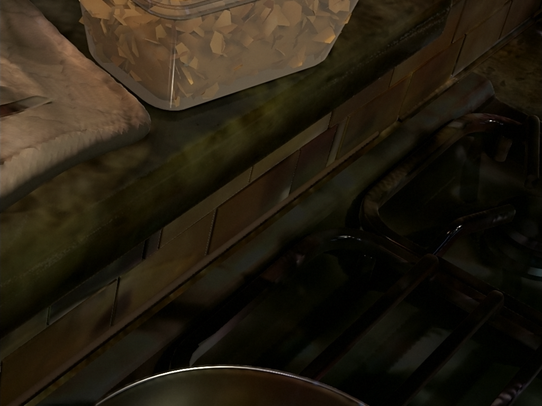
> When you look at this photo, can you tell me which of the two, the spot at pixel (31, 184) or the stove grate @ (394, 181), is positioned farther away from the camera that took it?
The stove grate @ (394, 181)
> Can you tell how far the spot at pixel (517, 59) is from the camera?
About 48.3 in
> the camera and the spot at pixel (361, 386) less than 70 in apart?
Yes
